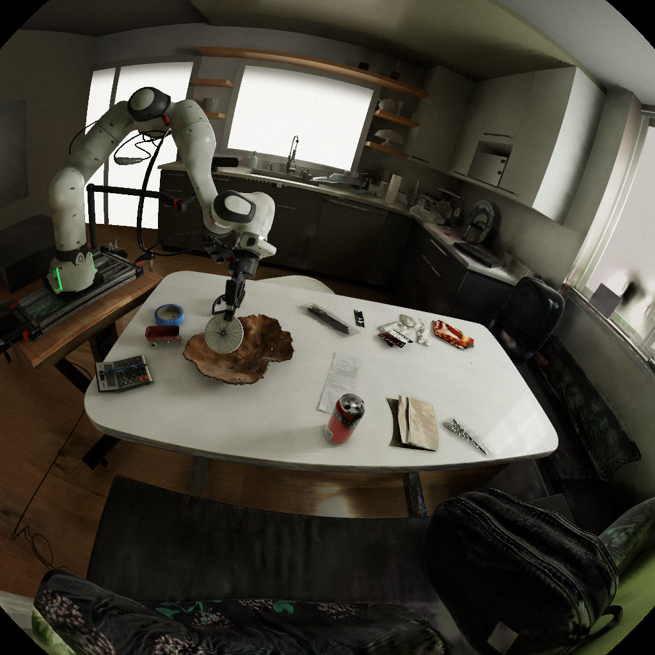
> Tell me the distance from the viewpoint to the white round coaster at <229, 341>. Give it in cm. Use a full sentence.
The distance between the lens and the white round coaster at <229, 341> is 71.7 centimetres.
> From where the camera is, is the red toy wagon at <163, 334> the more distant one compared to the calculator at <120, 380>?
Yes.
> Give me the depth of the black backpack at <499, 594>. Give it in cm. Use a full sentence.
The black backpack at <499, 594> has a depth from the camera of 32.4 centimetres.
